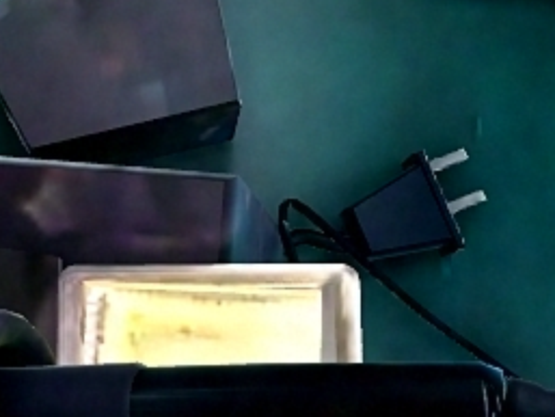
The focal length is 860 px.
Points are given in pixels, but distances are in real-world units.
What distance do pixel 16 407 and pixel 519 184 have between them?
237 millimetres

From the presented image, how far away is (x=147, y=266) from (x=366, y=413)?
8.3 cm

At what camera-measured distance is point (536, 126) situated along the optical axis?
342mm

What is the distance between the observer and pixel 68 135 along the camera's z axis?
10.68 inches

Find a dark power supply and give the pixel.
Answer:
[91, 78]

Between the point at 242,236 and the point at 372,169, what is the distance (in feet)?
0.375

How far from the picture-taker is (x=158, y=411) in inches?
5.58

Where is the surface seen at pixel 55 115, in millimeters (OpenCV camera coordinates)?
(-72, -30, 272)

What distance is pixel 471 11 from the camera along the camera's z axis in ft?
1.140

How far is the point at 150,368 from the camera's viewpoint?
149 millimetres

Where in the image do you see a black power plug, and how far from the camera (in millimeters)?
(394, 227), 309 millimeters

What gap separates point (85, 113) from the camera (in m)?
0.273

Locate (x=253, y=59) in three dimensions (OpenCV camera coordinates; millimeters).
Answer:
(-10, -57, 335)

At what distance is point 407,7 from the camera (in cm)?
34.5

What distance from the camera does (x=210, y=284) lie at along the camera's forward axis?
207mm
